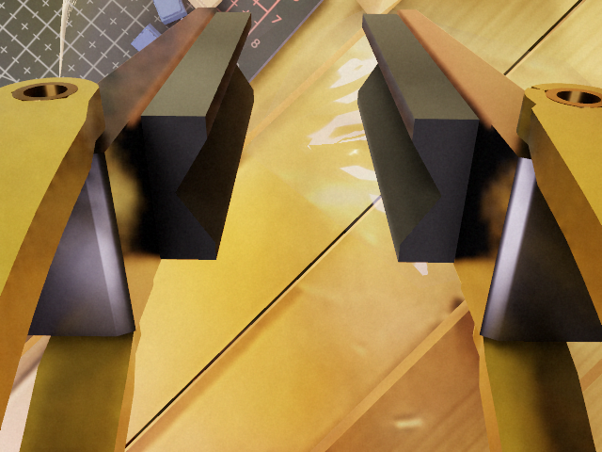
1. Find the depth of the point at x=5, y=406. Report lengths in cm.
2.6 centimeters.
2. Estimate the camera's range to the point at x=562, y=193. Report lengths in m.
0.041 meters.
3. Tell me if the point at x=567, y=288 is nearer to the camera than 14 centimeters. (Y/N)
Y.
